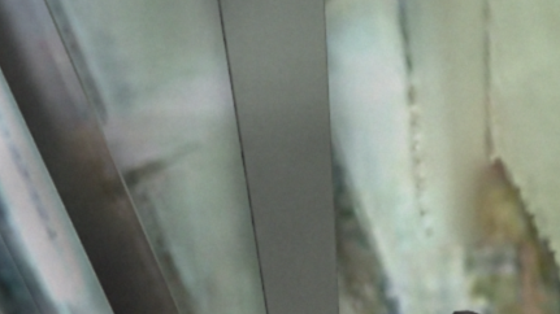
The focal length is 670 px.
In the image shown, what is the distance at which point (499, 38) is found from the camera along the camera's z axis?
0.199 m

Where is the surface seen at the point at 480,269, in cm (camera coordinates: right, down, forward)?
(6.3, 3.6, 21.6)

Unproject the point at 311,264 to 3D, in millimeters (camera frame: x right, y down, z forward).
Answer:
(9, 32, 198)

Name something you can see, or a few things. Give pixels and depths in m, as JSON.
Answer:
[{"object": "dark hook spanner", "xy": [281, 52], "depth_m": 0.182}]

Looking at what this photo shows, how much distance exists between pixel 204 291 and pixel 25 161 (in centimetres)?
7.9

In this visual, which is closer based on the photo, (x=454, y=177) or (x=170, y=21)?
(x=170, y=21)

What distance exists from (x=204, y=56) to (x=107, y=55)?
0.086 ft

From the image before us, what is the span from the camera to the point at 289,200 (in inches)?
7.58

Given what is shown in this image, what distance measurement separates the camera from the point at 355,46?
0.192 meters

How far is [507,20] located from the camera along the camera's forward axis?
19.8cm

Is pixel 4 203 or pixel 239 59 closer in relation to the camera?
pixel 4 203

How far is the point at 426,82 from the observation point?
0.198m

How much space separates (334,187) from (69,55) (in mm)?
84

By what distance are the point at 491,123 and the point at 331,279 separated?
67 mm

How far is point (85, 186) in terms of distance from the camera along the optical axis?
7.14 inches

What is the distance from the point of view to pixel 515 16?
19.9cm

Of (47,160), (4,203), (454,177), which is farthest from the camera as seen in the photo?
(454,177)

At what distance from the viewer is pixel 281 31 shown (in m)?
0.181
